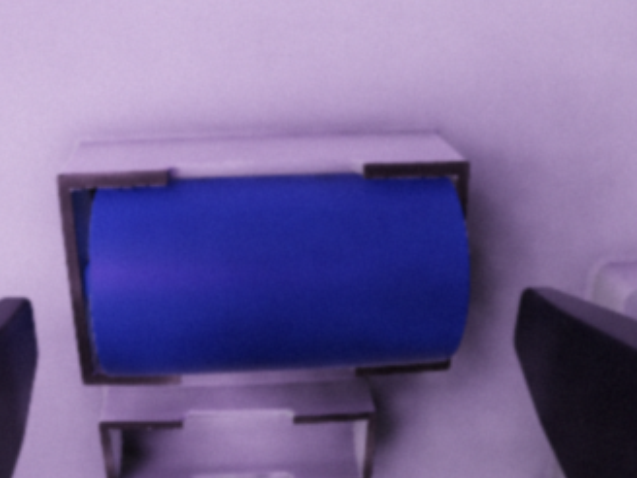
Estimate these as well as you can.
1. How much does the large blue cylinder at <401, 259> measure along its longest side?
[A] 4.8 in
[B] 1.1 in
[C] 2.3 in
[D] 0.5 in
[C]
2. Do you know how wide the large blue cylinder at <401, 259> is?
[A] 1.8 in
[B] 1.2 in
[B]
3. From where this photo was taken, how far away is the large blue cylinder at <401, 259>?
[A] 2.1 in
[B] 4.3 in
[B]
